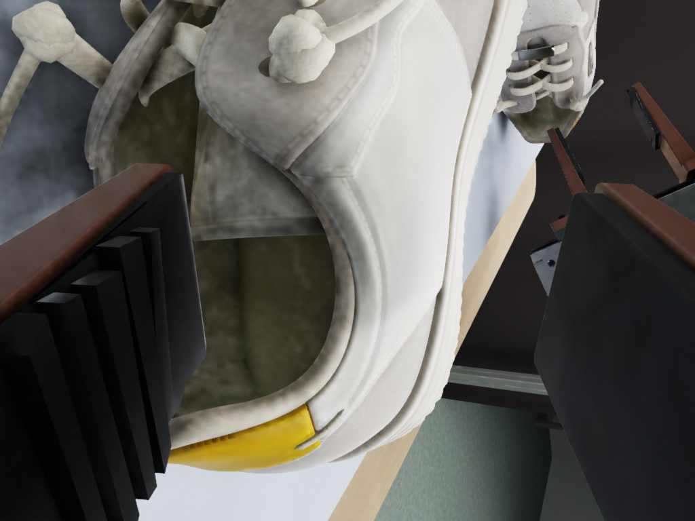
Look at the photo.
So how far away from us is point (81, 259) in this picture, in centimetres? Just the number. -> 4.2
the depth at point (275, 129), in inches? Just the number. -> 2.7
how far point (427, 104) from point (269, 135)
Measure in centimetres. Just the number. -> 3.0
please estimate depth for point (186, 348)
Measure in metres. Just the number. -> 0.065
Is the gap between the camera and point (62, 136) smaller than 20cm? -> yes
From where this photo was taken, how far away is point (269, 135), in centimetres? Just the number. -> 7.0
